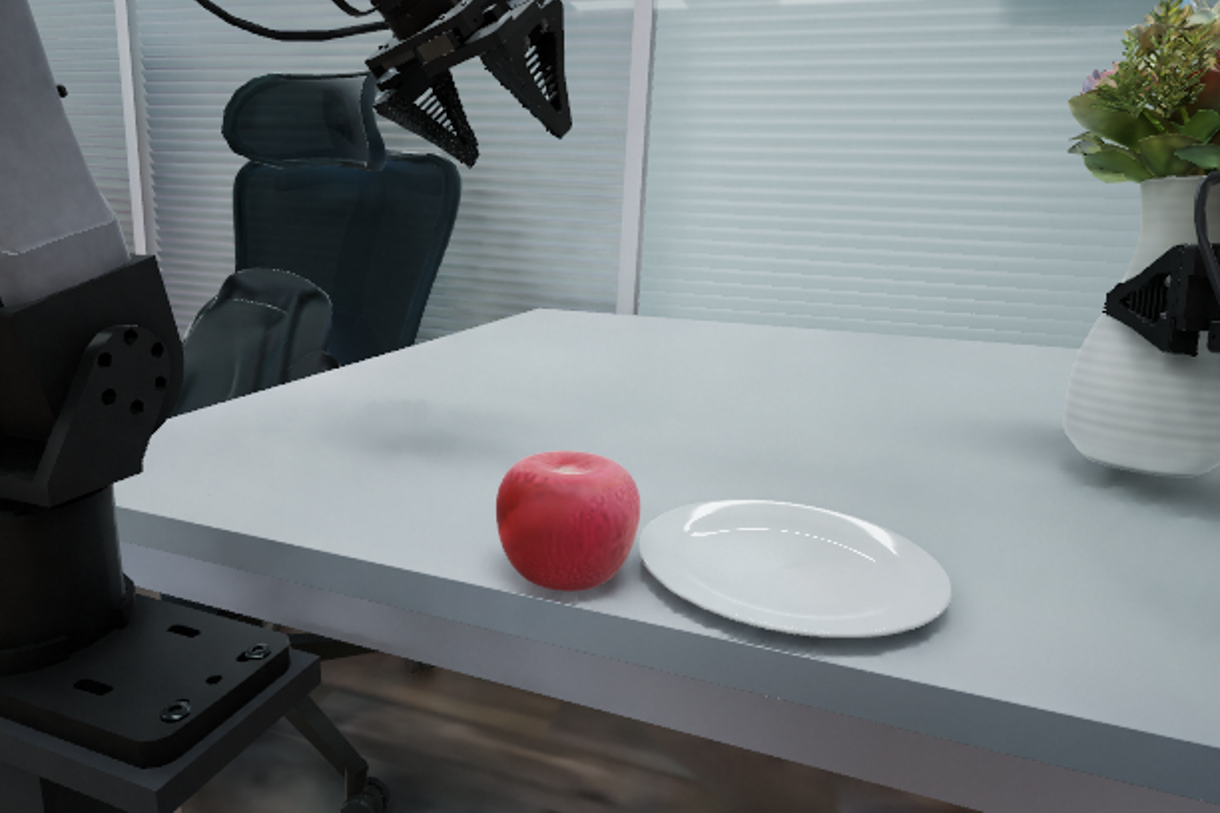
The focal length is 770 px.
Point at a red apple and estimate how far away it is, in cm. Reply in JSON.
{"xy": [595, 517], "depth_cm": 36.4}
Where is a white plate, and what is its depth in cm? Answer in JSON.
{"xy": [830, 586], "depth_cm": 39.0}
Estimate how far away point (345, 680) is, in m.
1.522
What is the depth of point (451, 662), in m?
0.443
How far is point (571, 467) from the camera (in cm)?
40.0
